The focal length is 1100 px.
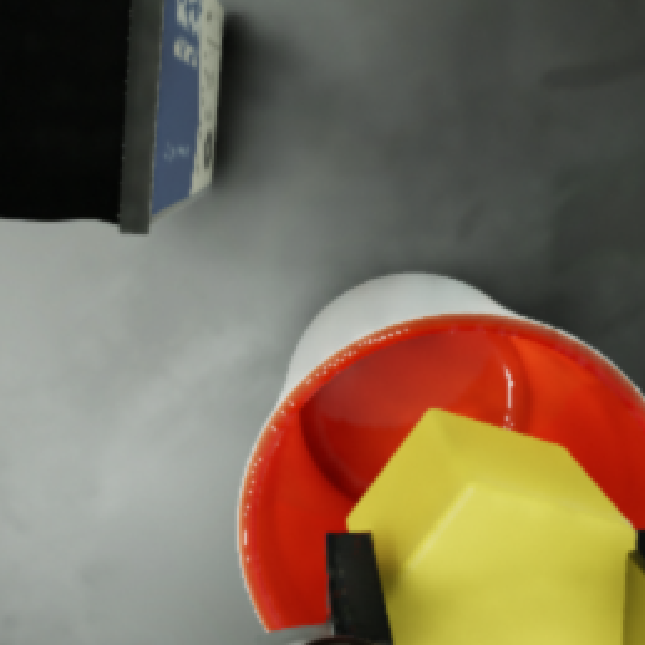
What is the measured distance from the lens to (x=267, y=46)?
0.311m

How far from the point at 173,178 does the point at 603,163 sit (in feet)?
0.483

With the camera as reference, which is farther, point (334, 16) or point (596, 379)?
point (334, 16)

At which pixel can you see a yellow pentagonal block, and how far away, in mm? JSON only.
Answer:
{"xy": [451, 556], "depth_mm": 156}

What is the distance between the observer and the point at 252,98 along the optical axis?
31.4 cm

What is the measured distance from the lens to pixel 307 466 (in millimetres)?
306

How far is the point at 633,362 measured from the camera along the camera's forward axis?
1.082 feet

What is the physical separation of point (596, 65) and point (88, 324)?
0.538ft

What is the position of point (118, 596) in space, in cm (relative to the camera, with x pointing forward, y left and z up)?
(34.2, 6.4, -8.6)

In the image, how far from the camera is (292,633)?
5.45 inches

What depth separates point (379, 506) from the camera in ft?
0.599

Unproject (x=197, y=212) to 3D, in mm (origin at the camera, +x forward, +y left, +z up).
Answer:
(319, 36, 32)

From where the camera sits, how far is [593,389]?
234 millimetres

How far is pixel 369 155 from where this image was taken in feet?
1.041

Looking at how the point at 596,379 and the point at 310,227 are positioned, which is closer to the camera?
the point at 596,379

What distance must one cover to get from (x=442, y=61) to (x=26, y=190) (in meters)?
0.157
